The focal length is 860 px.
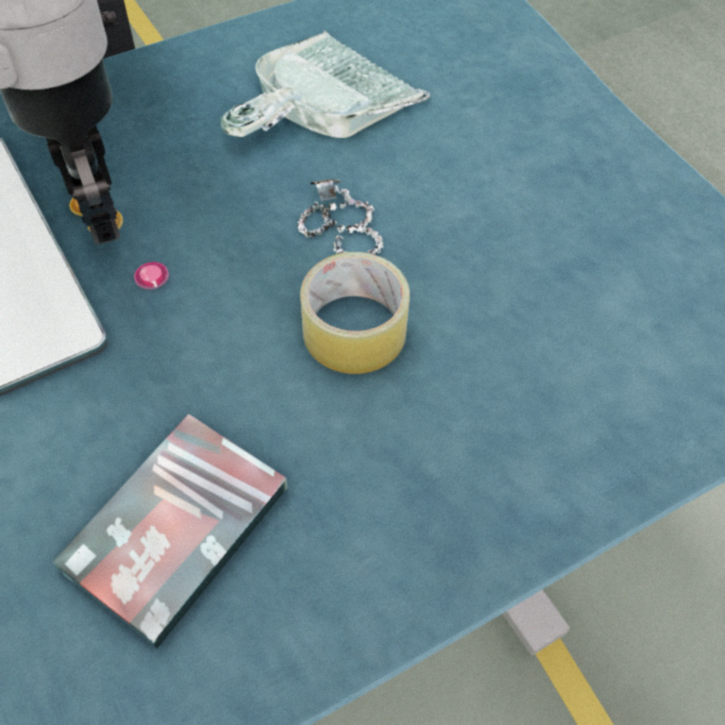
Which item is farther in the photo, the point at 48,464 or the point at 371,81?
the point at 371,81

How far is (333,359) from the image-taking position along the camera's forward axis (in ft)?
2.315

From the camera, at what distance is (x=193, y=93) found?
0.916 metres

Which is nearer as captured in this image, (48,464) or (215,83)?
(48,464)

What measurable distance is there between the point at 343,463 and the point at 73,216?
36.8cm

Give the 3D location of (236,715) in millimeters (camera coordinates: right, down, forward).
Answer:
(-83, 233, 565)

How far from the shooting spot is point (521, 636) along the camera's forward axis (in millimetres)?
1313

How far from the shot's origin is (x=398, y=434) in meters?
0.686

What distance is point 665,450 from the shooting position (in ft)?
2.238

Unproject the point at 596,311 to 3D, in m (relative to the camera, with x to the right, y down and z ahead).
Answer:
(0.207, -0.045, 0.760)

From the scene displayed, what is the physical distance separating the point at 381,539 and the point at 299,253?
0.289m

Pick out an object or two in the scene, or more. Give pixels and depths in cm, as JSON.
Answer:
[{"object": "yellow tape roll", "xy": [324, 280], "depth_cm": 73.0}, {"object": "pink whiteboard magnet", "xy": [147, 278], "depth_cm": 76.3}]

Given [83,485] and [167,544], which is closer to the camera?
[167,544]

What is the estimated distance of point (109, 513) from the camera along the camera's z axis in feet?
2.054

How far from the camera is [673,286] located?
778mm

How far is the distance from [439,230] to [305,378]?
0.207 meters

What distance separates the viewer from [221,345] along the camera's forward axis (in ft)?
2.403

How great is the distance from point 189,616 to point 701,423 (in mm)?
429
